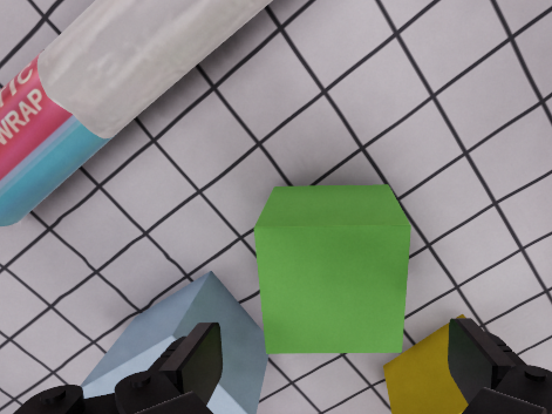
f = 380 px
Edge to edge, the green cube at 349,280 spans 7.0 cm.
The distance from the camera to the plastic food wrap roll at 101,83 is 17.1 cm.
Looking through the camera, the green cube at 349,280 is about 18.0 cm away.
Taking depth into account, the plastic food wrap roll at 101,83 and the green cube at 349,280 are 14.3 cm apart.
